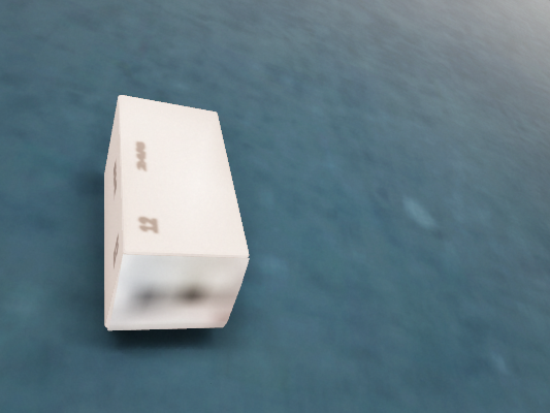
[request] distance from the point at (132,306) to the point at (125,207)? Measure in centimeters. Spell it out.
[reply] two centimetres
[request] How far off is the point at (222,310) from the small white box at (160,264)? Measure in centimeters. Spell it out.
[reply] two centimetres
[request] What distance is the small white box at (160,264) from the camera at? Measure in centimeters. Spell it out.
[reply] eleven centimetres
